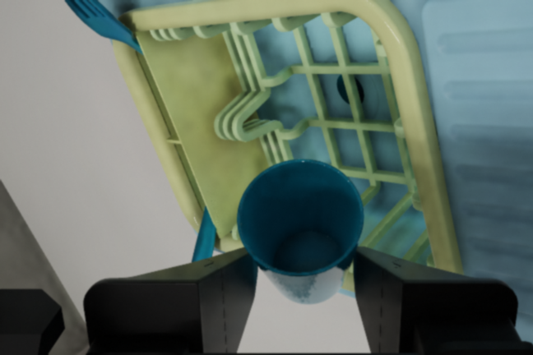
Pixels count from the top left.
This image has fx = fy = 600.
The side offset from the fingertips to the blue toy fork at 100,18 works out to 9.6 cm to the left.
Aligning the TCP with the yellow green dish rack at 205,43 requires a shift to the left.
The camera sees the blue toy fork at 100,18 at a depth of 27.9 cm.
Looking down the gripper's axis, the fingertips are behind the yellow green dish rack at 205,43 by 11.9 cm.
